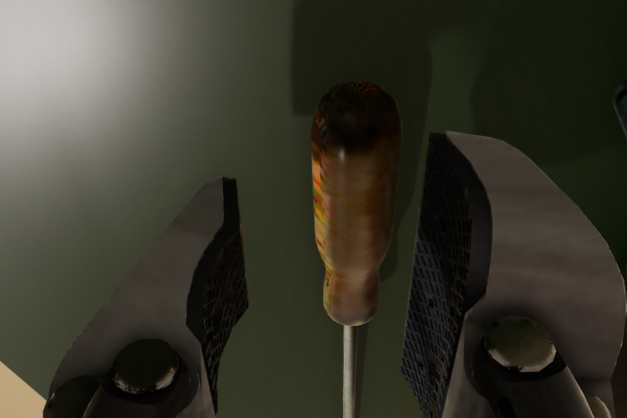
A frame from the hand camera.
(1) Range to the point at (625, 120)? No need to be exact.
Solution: That's 5 inches.
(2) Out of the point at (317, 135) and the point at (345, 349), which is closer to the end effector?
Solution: The point at (317, 135) is nearest.
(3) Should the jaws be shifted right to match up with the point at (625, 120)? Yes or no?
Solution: Yes
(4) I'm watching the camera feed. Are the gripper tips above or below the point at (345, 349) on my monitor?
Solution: The gripper tips appear above the point at (345, 349) in the photo.
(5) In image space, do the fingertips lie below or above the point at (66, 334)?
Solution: The fingertips appear above the point at (66, 334) in the camera image.
